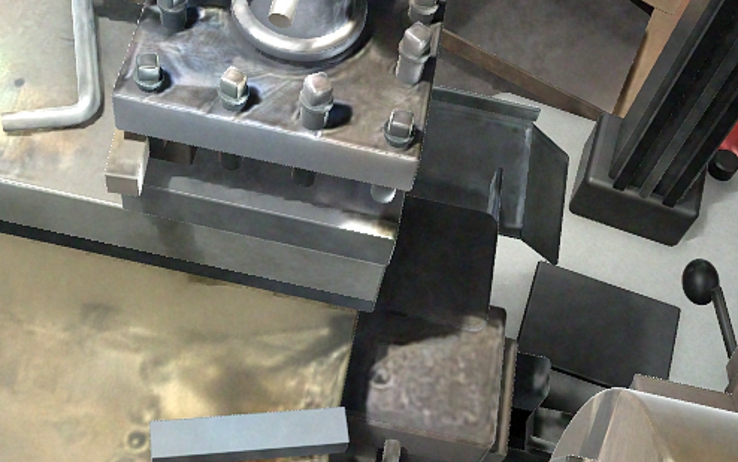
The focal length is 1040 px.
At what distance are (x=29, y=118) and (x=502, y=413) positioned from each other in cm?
33.0

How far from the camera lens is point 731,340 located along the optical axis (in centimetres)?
91.2

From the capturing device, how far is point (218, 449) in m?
0.531

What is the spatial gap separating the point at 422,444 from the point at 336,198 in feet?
0.628

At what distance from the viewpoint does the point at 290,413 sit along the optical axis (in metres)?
0.546

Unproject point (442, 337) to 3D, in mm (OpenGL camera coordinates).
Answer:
(46, -67, -656)

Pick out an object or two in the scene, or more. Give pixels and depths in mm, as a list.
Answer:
- grey steel block (260, 438): 537 mm
- steel hex key (56, 120): 551 mm
- black knob lever (702, 289): 910 mm

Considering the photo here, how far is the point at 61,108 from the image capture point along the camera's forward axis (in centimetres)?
55.3

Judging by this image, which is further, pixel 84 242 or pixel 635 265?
pixel 635 265

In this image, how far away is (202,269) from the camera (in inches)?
23.35

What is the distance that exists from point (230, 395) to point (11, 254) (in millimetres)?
151

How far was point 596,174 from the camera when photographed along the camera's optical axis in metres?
1.397

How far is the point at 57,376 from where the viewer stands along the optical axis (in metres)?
0.558

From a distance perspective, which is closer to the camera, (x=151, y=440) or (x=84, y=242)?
(x=151, y=440)

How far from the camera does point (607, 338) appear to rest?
136.0 centimetres

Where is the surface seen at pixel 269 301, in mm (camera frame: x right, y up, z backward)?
(-57, -40, -599)

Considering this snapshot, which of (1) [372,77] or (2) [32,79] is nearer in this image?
(1) [372,77]

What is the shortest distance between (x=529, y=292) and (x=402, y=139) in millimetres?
954
